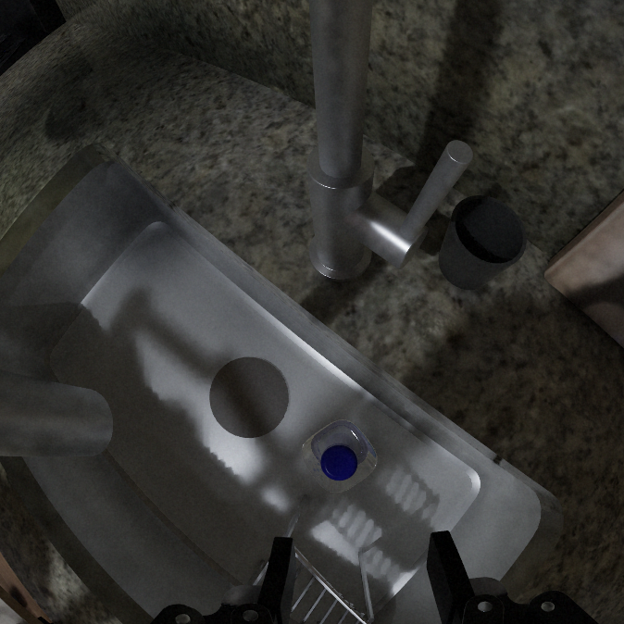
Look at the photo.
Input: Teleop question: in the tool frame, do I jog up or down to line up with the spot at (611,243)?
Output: In the end effector's frame, the vertical direction toward the spot at (611,243) is up.
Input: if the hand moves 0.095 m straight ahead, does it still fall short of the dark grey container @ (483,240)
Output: yes
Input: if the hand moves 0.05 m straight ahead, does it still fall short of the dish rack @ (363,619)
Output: yes
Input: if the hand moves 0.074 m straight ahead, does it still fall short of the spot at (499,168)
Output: yes
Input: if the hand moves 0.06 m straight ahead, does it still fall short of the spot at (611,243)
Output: yes
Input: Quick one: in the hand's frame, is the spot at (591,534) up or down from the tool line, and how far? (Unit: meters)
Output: In the tool frame, the vertical correction needed to align with the spot at (591,534) is 0.103 m down.
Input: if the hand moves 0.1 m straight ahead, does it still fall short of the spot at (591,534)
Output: no
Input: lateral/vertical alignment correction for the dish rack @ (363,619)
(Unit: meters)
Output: Move 0.009 m to the right and 0.172 m down.
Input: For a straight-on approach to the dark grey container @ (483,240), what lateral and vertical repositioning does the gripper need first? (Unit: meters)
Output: Adjust 0.109 m to the right and 0.141 m up.
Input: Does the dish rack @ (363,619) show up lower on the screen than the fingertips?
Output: Yes.
